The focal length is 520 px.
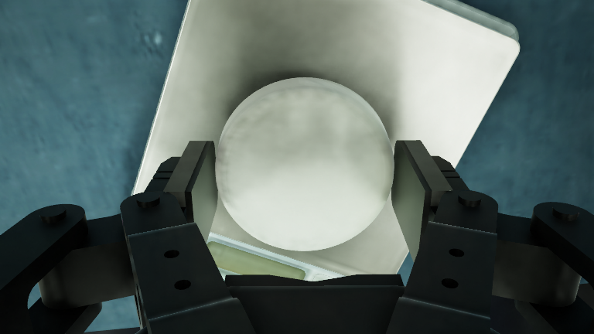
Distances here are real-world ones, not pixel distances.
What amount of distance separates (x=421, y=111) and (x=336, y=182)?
39mm

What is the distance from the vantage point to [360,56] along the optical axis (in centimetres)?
16.1

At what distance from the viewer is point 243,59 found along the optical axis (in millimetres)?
162

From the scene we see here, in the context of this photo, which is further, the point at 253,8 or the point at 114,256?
the point at 253,8

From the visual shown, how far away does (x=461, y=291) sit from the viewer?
7.6 cm

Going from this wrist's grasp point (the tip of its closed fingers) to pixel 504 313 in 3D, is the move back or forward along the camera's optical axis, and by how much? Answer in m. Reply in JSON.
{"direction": "forward", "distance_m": 0.343}

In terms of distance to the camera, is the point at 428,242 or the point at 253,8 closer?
the point at 428,242

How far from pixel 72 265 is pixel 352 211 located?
0.273ft

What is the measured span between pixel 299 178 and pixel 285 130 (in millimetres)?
16

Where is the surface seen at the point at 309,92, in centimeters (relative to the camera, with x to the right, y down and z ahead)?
(0.4, -2.1, 14.5)

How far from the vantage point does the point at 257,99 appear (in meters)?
0.15

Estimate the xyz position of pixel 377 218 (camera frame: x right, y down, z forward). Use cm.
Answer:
(2.9, 1.8, 18.5)

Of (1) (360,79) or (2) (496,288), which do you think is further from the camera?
(1) (360,79)

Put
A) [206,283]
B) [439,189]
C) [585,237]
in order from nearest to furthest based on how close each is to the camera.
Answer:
[206,283] → [585,237] → [439,189]

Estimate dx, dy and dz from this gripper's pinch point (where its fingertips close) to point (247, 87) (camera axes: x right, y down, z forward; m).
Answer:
(-0.018, -0.027, 0.010)

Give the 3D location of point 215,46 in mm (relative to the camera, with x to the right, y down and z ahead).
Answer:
(-25, -37, 160)

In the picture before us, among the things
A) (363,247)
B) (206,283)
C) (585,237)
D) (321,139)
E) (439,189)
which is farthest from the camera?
(363,247)

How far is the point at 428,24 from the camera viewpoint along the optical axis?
6.21 inches

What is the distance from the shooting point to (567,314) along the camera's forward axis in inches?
4.27

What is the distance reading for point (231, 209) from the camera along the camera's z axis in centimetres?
15.9

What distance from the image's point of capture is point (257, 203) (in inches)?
6.21

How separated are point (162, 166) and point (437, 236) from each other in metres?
0.08

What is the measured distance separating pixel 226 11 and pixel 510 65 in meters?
0.09

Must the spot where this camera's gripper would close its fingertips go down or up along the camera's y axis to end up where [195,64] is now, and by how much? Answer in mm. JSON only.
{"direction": "up", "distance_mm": 34}

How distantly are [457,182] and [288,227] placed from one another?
54 millimetres

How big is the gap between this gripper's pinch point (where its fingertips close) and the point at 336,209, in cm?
1.5

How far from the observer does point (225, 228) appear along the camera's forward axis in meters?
0.19
